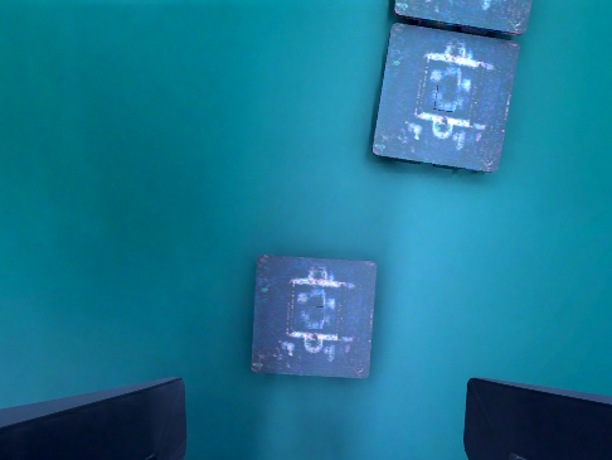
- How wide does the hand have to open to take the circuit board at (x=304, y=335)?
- around 38 millimeters
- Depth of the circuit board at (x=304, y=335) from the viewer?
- around 122 millimeters
